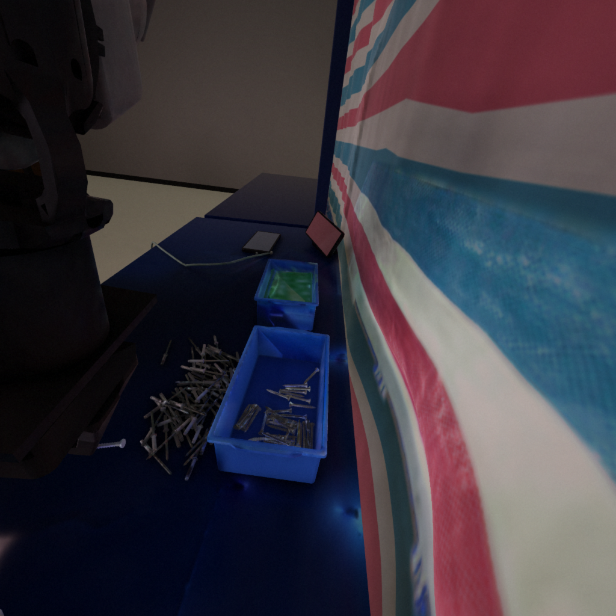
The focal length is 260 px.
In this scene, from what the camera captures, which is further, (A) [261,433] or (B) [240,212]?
(B) [240,212]

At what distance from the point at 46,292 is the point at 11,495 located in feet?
0.740

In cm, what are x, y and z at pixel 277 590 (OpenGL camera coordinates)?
(-2.1, -18.7, -17.0)

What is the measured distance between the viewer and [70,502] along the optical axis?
19.7 centimetres

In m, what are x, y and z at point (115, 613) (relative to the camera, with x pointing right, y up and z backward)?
(-0.117, -0.185, -0.155)

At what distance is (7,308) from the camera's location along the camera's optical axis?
8.7 cm

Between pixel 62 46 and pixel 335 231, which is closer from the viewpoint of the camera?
pixel 62 46

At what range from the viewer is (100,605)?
15.7 centimetres

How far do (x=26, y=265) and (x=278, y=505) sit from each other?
0.738 feet

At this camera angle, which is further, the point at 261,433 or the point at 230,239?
the point at 230,239

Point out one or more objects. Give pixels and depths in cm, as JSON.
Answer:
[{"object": "blue bin", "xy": [234, 453], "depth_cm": 20.8}]

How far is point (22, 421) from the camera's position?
0.091m

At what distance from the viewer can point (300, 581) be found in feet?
0.571

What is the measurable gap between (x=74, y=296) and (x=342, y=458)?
24.1 cm

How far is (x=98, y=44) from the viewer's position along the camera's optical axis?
93mm

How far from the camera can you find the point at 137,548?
0.179 meters

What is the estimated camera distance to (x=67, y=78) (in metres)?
0.071

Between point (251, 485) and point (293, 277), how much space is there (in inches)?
12.59
